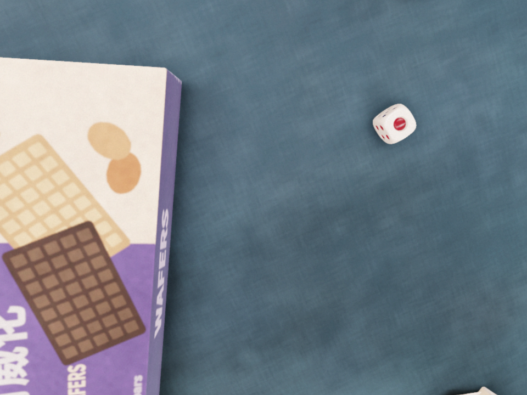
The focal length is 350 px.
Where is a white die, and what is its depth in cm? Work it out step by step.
Pixel: (400, 117)
Edges: (378, 134), (411, 113)
Size in pixels = sqrt((411 - 378)^2 + (134 - 113)^2) = 39 px
True size: about 2.2 cm
Depth = focal length * true size / size in pixels = 350 * 2.2 / 39 = 19.7 cm
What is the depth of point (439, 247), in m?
0.24
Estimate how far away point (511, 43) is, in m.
0.22
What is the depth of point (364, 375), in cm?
25.0
